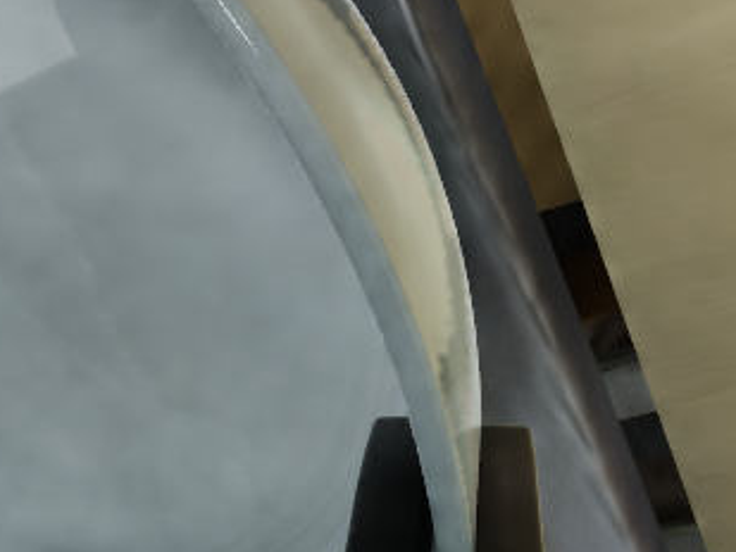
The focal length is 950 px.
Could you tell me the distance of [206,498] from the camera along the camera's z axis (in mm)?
176

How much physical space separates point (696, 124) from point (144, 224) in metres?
0.094

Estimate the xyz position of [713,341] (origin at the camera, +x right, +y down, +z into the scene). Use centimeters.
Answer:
(6.6, 1.3, 17.7)

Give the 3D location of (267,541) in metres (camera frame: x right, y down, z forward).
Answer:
(-0.017, 0.046, 0.171)

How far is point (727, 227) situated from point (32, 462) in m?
0.137

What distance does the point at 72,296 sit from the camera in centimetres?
16.5

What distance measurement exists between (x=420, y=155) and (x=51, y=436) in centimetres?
11.5

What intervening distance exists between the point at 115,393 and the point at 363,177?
11.3 cm

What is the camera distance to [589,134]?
6.62 inches

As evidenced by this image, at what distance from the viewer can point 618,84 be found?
0.533 ft

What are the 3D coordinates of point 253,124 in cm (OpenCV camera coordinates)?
(-1.6, -2.2, 13.9)

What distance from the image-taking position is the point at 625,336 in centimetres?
89.1

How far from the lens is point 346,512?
158mm

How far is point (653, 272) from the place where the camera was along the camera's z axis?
0.576ft

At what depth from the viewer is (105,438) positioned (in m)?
0.178

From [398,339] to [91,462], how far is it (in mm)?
127

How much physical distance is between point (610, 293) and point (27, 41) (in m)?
0.908

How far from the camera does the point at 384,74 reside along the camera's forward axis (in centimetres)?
9.6
